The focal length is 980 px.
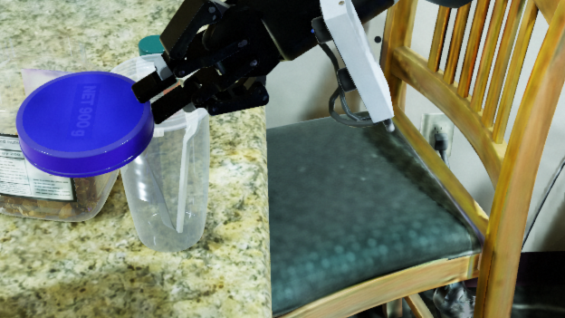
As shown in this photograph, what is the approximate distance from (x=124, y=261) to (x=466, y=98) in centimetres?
84.4

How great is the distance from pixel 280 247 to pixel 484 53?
1.499 feet

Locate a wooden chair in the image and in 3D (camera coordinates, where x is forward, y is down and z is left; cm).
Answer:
(360, 196), at (159.5, 6.1, -12.8)

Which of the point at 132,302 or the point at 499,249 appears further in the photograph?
the point at 499,249

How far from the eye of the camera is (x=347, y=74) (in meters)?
0.809

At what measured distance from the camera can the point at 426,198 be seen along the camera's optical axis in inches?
63.25

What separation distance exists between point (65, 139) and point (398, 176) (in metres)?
0.928

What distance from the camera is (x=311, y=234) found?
1530 mm

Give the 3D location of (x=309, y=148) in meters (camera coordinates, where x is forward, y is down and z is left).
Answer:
(1.701, -0.019, -0.046)

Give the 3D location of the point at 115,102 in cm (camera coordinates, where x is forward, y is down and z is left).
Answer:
(82.9, -4.8, 14.2)

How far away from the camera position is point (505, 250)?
155.1cm

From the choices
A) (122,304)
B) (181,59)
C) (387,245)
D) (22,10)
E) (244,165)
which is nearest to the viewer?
(181,59)

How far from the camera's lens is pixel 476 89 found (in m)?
1.618

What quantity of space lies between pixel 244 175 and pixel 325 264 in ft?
1.383

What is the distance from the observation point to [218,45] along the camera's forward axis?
0.821 metres

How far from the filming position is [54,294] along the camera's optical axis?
3.157 feet

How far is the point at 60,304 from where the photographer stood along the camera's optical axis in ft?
3.122
